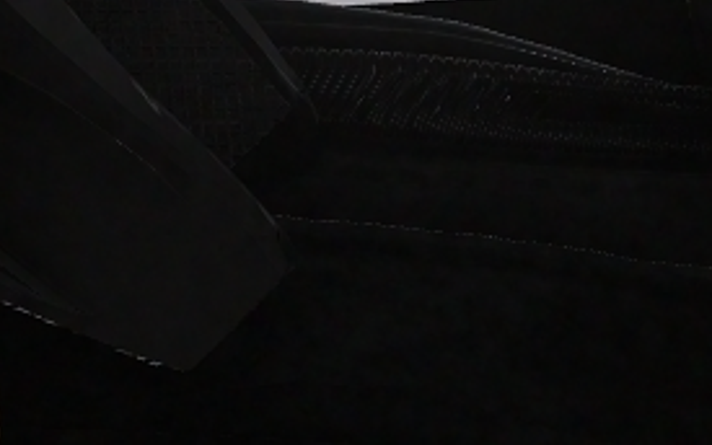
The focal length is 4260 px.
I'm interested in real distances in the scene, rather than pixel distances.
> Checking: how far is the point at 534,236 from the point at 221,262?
5.0 centimetres
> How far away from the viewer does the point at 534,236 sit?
52.6 centimetres
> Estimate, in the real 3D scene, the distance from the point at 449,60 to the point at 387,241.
2.8 centimetres
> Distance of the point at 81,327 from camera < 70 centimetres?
yes
